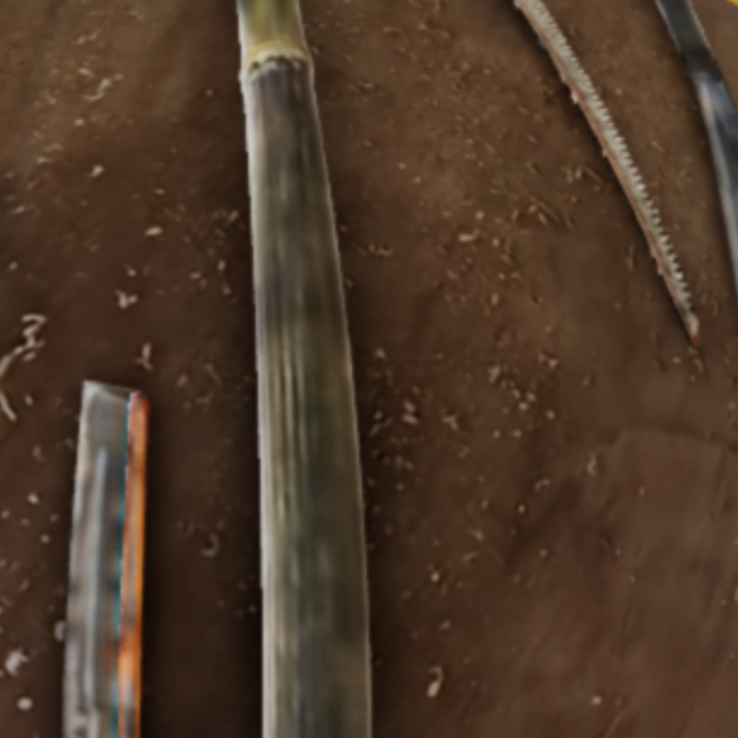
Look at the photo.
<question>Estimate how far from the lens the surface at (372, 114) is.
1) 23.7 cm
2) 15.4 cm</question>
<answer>1) 23.7 cm</answer>
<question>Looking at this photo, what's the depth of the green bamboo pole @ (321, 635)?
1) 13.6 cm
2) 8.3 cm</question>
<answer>1) 13.6 cm</answer>
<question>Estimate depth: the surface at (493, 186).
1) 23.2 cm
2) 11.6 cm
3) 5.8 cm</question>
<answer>1) 23.2 cm</answer>
